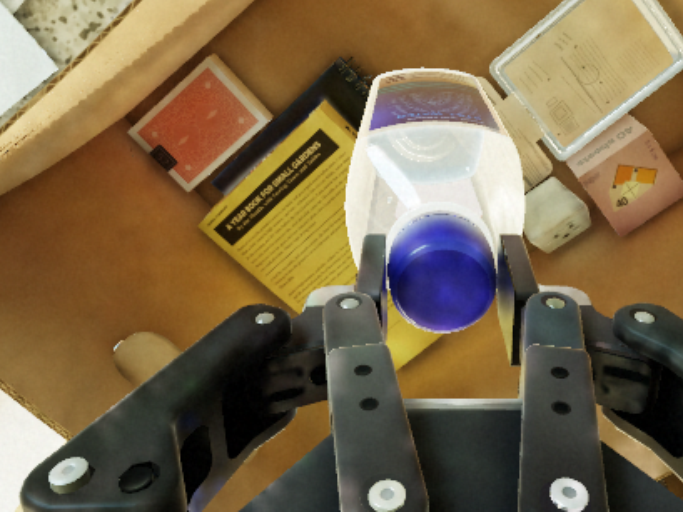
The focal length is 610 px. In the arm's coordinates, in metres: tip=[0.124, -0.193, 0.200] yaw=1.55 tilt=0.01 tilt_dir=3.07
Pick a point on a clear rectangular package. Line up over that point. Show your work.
Clear rectangular package: at (568, 107)
Going straight down, the gripper lands at: (427, 133)
Gap right in the image: about 0.113 m
Gap up in the image: about -0.018 m (as if seen from straight overhead; perspective puts the point's pixel above the landing spot)
Image right, in the arm's axes = (cos(yaw), sin(yaw)) = (cos(1.55), sin(1.55)) = (0.021, 1.000)
Image up, in the arm's axes = (-sin(yaw), cos(yaw)) = (-1.000, 0.021)
Move = gap right * image right + gap up * image up = 0.113 * (0.021, 1.000) + (-0.018) * (-1.000, 0.021) = (0.020, 0.113) m
Target = tip + move = (0.124, -0.193) + (0.020, 0.113) = (0.144, -0.080) m
Length of the move = sqrt(0.020^2 + 0.113^2) = 0.115 m
Already lined up (within 0.02 m)? 0.115 >= 0.02, so no
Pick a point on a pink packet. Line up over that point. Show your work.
Pink packet: at (605, 170)
Going straight down, the gripper lands at: (427, 133)
Gap right in the image: about 0.133 m
Gap up in the image: about -0.055 m
Image right, in the arm's axes = (cos(yaw), sin(yaw)) = (cos(1.55), sin(1.55)) = (0.021, 1.000)
Image up, in the arm's axes = (-sin(yaw), cos(yaw)) = (-1.000, 0.021)
Move = gap right * image right + gap up * image up = 0.133 * (0.021, 1.000) + (-0.055) * (-1.000, 0.021) = (0.058, 0.132) m
Target = tip + move = (0.124, -0.193) + (0.058, 0.132) = (0.182, -0.061) m
Length of the move = sqrt(0.058^2 + 0.132^2) = 0.144 m
Already lined up (within 0.02 m)? 0.144 >= 0.02, so no
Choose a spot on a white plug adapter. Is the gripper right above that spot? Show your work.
White plug adapter: at (555, 202)
Going straight down, the gripper lands at: (427, 133)
Gap right in the image: about 0.103 m
Gap up in the image: about -0.086 m
Image right, in the arm's axes = (cos(yaw), sin(yaw)) = (cos(1.55), sin(1.55)) = (0.021, 1.000)
Image up, in the arm's axes = (-sin(yaw), cos(yaw)) = (-1.000, 0.021)
Move = gap right * image right + gap up * image up = 0.103 * (0.021, 1.000) + (-0.086) * (-1.000, 0.021) = (0.088, 0.101) m
Target = tip + move = (0.124, -0.193) + (0.088, 0.101) = (0.212, -0.092) m
Length of the move = sqrt(0.088^2 + 0.101^2) = 0.134 m
Lined up (within 0.02 m)? 0.134 >= 0.02, so no
